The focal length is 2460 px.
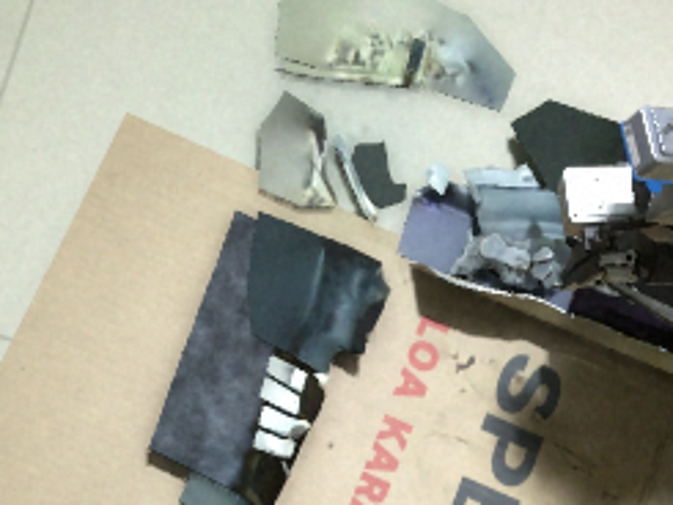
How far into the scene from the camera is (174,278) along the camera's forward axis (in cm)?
182.0

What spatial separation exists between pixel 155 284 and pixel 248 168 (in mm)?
122

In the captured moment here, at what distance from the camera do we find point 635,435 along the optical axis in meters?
1.85

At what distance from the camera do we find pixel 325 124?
1.91 m

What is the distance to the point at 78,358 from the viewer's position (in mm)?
1779

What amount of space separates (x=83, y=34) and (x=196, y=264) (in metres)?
0.21

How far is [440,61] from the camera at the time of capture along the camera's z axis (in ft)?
6.39

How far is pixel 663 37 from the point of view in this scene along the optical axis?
79.09 inches

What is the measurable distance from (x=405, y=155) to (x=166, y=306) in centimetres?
23.6

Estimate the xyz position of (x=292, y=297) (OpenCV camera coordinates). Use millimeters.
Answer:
(-32, 33, 1811)

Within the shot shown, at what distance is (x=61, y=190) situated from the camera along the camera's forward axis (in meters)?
1.84

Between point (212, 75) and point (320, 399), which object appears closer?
point (320, 399)

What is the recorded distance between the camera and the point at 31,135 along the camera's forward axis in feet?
6.07

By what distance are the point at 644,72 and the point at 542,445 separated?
347 millimetres

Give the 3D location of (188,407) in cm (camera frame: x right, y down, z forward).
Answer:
(-10.6, 11.1, 176.6)
